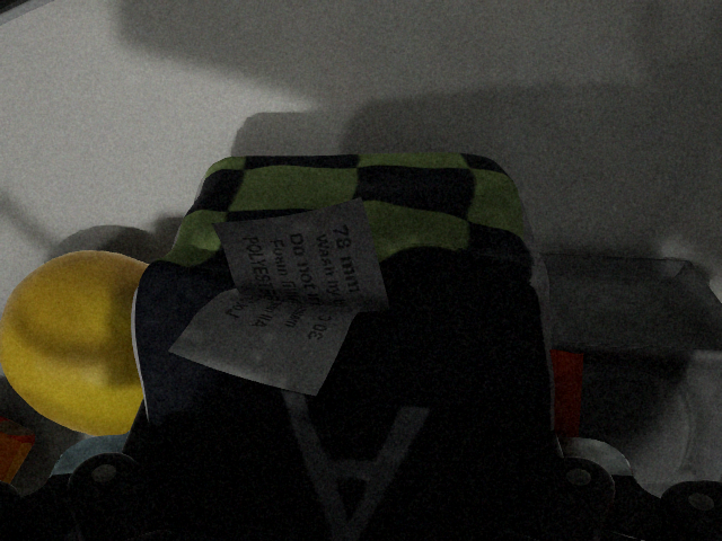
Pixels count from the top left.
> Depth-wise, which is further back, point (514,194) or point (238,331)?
point (514,194)
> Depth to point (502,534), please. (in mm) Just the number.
124
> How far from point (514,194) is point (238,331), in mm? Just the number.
91
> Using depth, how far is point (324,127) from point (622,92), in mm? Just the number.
85
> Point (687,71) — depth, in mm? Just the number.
240
